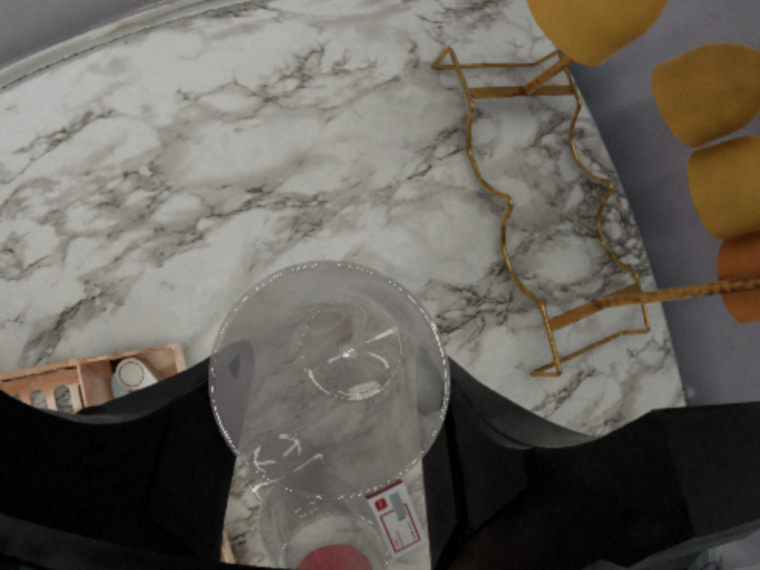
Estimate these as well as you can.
distance left right from fingers to the gold wine glass rack @ x=541, y=90?

18.8 centimetres right

distance left right from fingers to the yellow wine glass @ x=759, y=167?

30.5 centimetres right

Robot self-check: advance 20 centimetres in gripper direction; still short of the gold wine glass rack @ x=541, y=90? (yes/no)

yes

